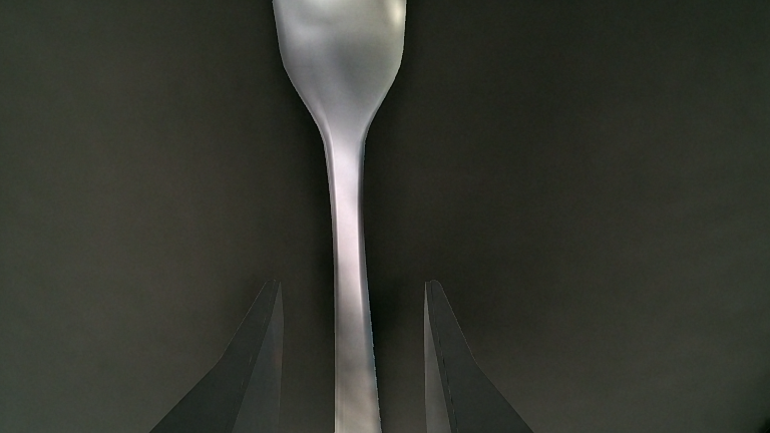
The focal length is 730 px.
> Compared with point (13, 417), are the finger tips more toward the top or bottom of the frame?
Top
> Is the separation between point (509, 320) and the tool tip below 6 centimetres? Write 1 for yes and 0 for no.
1
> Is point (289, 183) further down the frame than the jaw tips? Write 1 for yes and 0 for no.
0
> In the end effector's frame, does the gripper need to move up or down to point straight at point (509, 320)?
Down
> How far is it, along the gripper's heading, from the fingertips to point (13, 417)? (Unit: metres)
Approx. 0.017 metres
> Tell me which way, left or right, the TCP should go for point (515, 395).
Right
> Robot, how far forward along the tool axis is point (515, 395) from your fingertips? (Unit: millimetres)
Approx. 15 millimetres
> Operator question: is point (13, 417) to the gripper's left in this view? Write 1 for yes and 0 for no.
1
